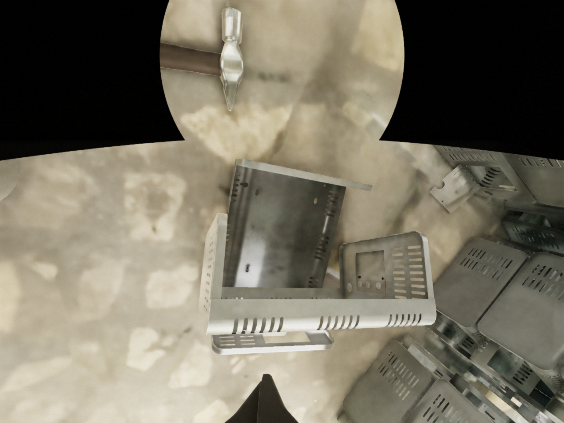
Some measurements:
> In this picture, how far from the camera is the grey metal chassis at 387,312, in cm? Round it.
27 cm
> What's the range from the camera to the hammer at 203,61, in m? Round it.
0.33 m
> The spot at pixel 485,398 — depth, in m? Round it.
0.42 m
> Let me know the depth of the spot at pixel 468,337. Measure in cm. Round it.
65 cm
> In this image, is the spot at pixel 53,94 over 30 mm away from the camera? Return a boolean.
false
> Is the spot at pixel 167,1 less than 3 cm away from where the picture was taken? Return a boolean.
true
